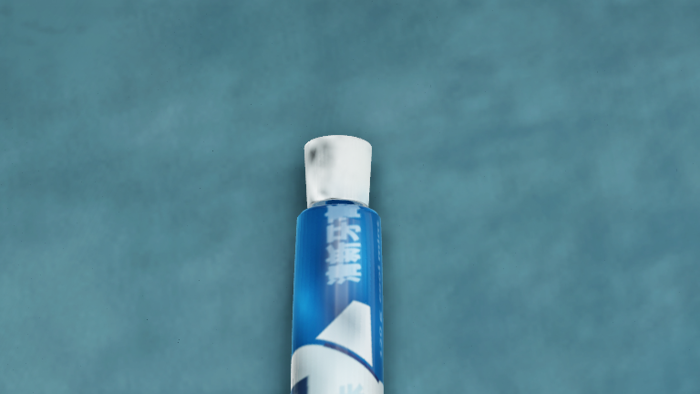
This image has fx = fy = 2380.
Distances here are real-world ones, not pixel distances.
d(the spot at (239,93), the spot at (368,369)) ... 15 centimeters
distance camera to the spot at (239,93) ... 104 centimeters
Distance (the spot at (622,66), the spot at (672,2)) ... 4 centimeters
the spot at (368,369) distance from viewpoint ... 97 centimeters
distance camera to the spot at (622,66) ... 104 centimeters
